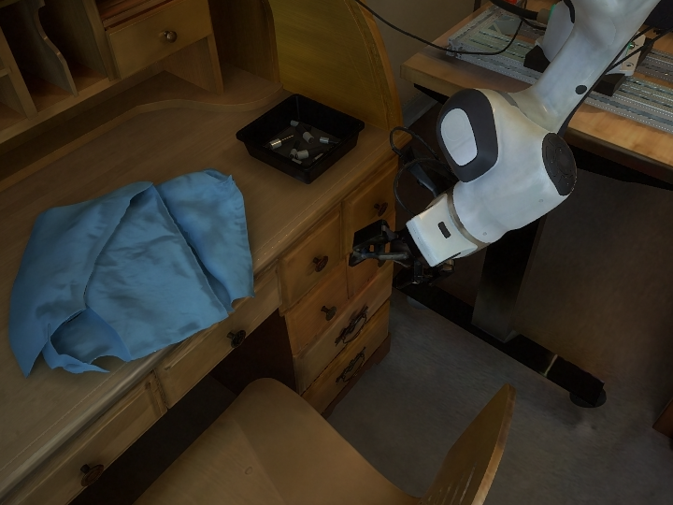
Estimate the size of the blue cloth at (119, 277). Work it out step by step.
Actual size ≈ 34.4 cm
Edge pixels: (9, 312), (247, 238)
Size in the image = sqrt((247 - 9)^2 + (312 - 238)^2) = 249 px
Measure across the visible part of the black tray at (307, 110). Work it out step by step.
Actual size ≈ 17.3 cm
Edge pixels: (261, 115), (343, 156)
Size in the image = sqrt((343 - 261)^2 + (156 - 115)^2) = 92 px
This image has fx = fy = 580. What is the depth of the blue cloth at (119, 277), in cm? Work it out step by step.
Depth = focal length * actual size / size in the image = 580 * 34.4 / 249 = 80.1 cm
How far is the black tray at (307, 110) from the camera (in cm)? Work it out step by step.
Depth = focal length * actual size / size in the image = 580 * 17.3 / 92 = 109.1 cm
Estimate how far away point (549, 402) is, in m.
1.560
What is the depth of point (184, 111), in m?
1.183
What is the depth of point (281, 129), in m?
1.129
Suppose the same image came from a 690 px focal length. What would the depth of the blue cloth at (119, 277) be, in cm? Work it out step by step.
Depth = focal length * actual size / size in the image = 690 * 34.4 / 249 = 95.3 cm
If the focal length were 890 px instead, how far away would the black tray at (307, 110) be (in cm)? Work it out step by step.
Depth = focal length * actual size / size in the image = 890 * 17.3 / 92 = 167.4 cm
